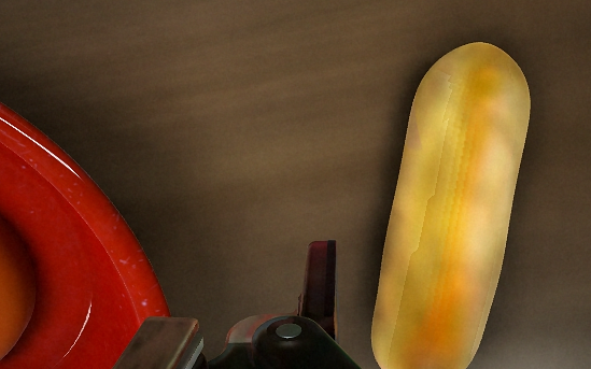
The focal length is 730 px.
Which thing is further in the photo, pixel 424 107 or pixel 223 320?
pixel 223 320

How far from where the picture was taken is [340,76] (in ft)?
0.657

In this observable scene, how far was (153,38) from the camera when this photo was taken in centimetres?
19.9

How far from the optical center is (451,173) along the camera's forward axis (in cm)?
18.2

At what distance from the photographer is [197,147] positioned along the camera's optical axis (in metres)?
0.210

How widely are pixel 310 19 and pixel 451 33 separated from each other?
0.124ft

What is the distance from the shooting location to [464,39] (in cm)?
19.5

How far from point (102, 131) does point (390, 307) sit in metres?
0.095

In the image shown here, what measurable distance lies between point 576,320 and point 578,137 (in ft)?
0.192

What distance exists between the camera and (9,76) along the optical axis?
0.205 metres

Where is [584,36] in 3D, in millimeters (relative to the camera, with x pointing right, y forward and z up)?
(76, 193, 39)

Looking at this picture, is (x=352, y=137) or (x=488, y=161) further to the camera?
(x=352, y=137)

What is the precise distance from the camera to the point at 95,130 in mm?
209

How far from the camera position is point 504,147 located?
17.9cm

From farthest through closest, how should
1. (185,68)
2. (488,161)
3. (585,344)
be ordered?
(585,344) → (185,68) → (488,161)

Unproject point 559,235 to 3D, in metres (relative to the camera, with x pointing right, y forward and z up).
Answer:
(0.077, 0.214, -0.015)

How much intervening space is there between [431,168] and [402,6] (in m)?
0.044
